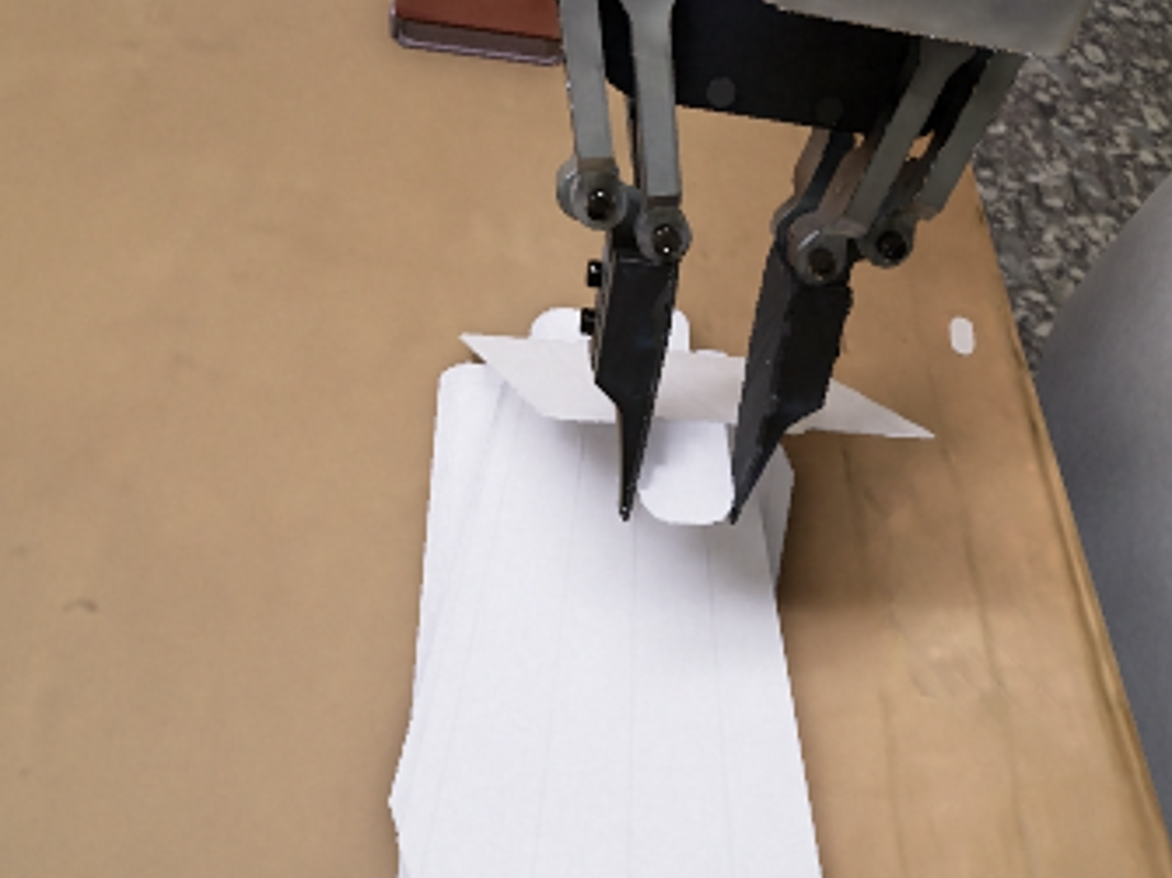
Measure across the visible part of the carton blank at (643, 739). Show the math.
True size ≈ 13.0 cm
Endpoints: (433, 689), (803, 778)
Size in the image = √((803 − 433)² + (778 − 689)²) = 381 px
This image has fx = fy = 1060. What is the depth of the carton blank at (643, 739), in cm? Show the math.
Distance from the camera = focal length × true size / size in the image = 1060 × 13.0 / 381 = 36.2 cm
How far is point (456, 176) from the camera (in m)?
0.475
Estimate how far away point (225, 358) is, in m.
0.408
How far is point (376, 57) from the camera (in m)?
0.498
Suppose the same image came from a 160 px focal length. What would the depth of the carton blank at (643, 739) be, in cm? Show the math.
Distance from the camera = focal length × true size / size in the image = 160 × 13.0 / 381 = 5.5 cm
